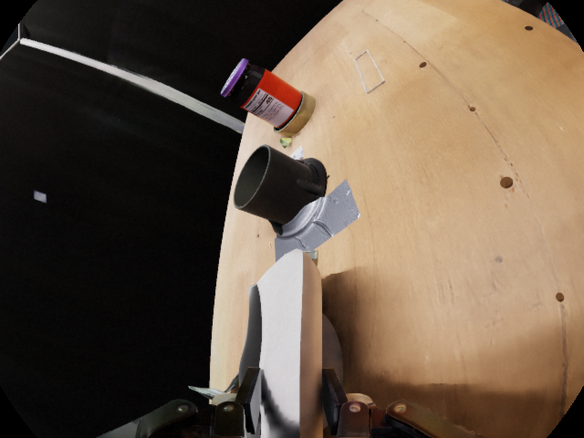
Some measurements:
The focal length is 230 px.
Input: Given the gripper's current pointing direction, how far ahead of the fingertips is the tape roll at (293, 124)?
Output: around 182 mm
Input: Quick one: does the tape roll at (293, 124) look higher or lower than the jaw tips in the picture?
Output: higher
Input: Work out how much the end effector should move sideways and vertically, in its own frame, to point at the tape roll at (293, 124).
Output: right 3 mm and up 261 mm
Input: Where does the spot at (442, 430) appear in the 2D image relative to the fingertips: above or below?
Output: below
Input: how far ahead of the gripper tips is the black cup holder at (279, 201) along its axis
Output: around 109 mm
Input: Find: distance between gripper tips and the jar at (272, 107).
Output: around 321 mm
